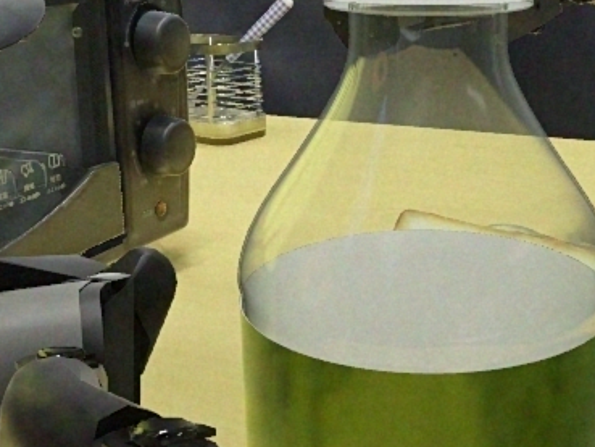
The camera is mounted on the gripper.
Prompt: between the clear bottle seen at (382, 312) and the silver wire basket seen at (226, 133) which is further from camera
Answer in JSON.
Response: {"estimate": "silver wire basket"}

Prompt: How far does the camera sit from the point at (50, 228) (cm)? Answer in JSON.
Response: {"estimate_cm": 49.9}

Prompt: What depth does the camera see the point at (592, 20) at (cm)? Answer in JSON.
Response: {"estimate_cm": 126.9}

